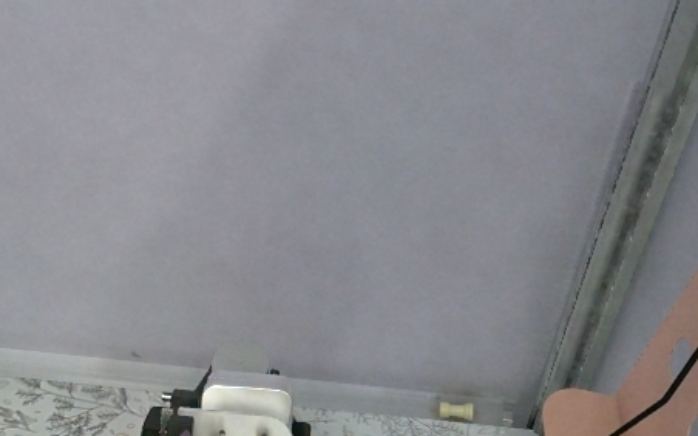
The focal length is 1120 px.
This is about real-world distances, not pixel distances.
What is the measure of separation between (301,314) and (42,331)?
0.239 m

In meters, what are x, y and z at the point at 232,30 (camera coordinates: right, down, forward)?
(-0.075, -0.121, 0.719)

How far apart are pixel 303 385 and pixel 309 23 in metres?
0.397

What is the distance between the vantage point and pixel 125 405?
962 mm

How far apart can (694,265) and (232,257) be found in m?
0.362

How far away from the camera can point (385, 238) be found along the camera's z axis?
33.71 inches

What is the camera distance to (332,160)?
2.619 ft

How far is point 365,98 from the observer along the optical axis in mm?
753

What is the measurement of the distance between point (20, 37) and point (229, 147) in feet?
0.530

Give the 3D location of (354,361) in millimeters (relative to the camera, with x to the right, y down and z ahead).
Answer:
(5, 125, 978)

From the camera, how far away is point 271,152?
797mm

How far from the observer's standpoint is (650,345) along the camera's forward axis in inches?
20.53

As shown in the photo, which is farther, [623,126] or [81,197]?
[81,197]

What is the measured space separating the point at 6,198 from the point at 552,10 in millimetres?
436

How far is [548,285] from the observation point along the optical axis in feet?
2.893

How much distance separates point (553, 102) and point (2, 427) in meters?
0.536

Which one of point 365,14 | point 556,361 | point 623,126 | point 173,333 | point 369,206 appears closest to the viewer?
point 365,14

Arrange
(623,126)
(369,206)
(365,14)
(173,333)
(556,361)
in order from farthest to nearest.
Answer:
(173,333) → (556,361) → (369,206) → (623,126) → (365,14)

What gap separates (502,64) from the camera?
28.49 inches

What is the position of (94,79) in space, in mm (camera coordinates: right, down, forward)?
(-173, -94, 758)

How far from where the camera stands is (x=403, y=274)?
88.6 cm

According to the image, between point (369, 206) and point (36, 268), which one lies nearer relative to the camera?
point (369, 206)

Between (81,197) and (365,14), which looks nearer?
(365,14)
